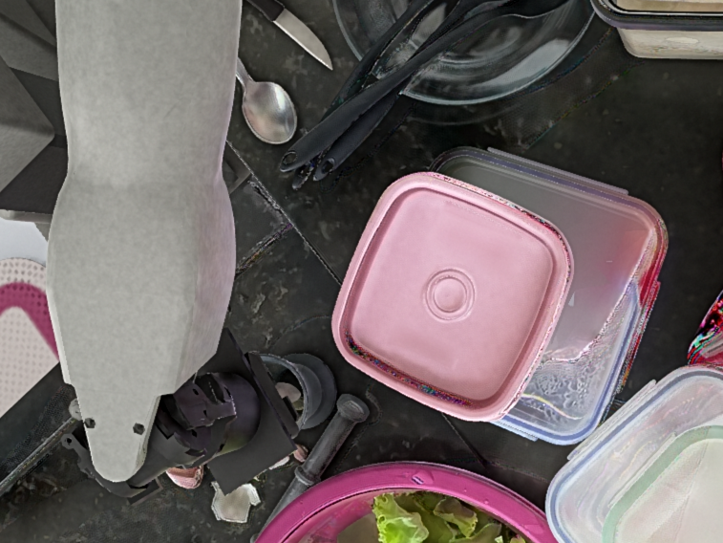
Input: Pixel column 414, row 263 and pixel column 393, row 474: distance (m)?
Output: 0.19
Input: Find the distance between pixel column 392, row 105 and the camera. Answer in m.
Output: 0.87
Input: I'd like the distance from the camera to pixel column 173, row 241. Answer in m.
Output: 0.62
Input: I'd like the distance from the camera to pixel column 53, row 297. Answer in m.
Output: 0.63
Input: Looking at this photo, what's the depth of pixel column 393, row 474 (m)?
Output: 0.84
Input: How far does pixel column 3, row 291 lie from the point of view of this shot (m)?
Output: 2.06
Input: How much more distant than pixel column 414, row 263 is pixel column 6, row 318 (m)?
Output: 1.33
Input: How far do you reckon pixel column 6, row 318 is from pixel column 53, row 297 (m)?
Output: 1.51
